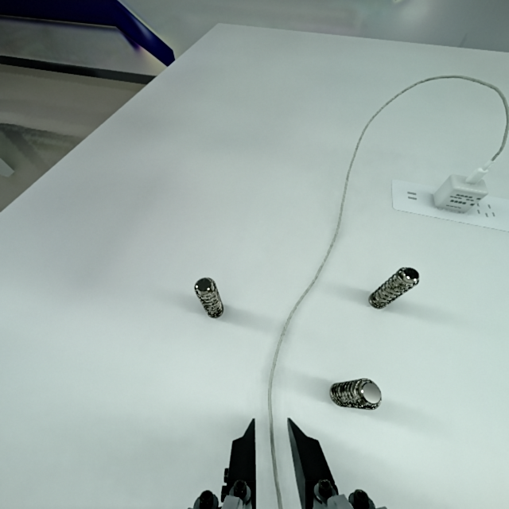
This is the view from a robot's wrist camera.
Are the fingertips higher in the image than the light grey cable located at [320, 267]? No.
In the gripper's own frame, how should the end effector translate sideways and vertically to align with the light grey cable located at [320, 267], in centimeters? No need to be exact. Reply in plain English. The alignment correction needed for the light grey cable located at [320, 267] in the gripper's frame is 6cm right and 11cm up.
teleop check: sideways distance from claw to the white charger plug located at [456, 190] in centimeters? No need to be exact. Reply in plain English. I need to move sideways to line up with the white charger plug located at [456, 190], and the move is 21cm right.
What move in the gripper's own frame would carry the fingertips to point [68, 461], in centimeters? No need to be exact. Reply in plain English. Measured from the fingertips in the gripper's frame, point [68, 461] lies 14cm left, 3cm down and 1cm forward.
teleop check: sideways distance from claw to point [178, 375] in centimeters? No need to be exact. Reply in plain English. I need to move sideways to line up with point [178, 375], and the move is 7cm left.
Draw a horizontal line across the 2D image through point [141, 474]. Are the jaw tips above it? Yes.
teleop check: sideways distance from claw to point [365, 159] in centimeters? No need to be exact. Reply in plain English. I need to move sideways to line up with point [365, 159], and the move is 15cm right.
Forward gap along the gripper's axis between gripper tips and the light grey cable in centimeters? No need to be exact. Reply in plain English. Counting only the direction the gripper points, the light grey cable is ahead of the jaw tips by 7cm.
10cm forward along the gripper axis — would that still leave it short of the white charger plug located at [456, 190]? no
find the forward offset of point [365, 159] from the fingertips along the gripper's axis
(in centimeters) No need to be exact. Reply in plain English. Measured along the approach axis, the fingertips are short of point [365, 159] by 15cm.
